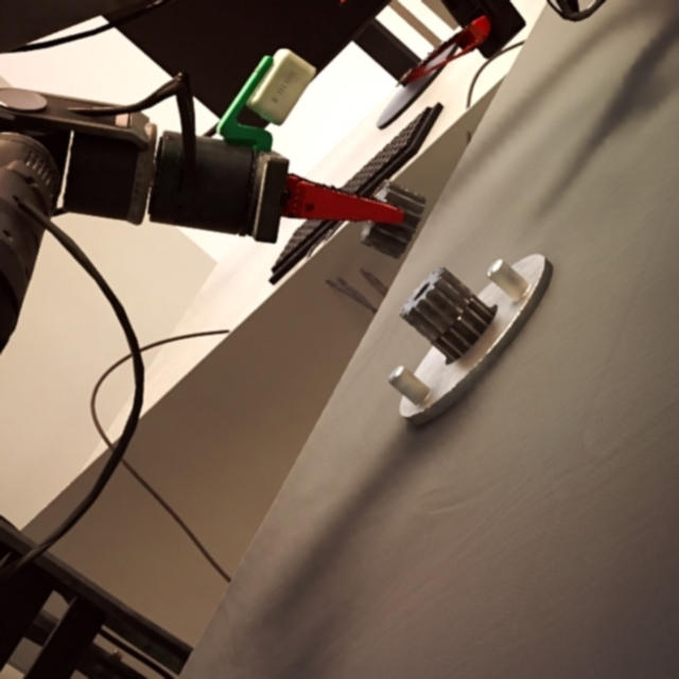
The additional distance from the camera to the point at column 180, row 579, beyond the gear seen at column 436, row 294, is 183 cm.
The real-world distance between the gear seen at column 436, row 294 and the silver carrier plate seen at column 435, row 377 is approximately 6 cm.
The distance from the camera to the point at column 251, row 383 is 295 cm.
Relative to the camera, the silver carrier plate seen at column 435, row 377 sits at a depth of 144 cm.
